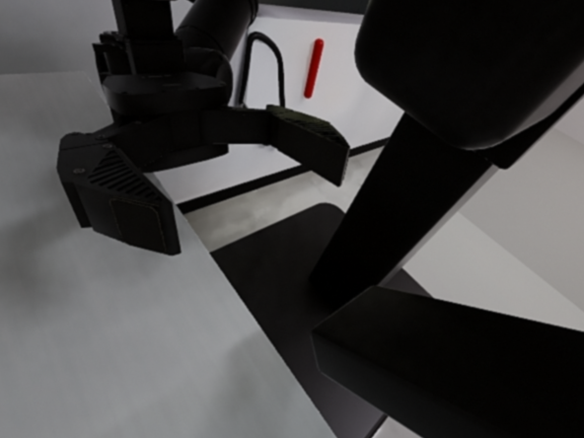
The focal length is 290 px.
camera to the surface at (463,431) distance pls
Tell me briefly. Its depth is about 11.5 cm.
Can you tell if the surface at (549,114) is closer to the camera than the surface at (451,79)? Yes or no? No.
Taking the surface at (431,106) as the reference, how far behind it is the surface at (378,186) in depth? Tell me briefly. It's 28.1 cm deeper.
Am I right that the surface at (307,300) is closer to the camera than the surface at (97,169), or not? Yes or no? No.
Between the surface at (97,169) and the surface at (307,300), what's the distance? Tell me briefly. I'd say 69.2 cm.
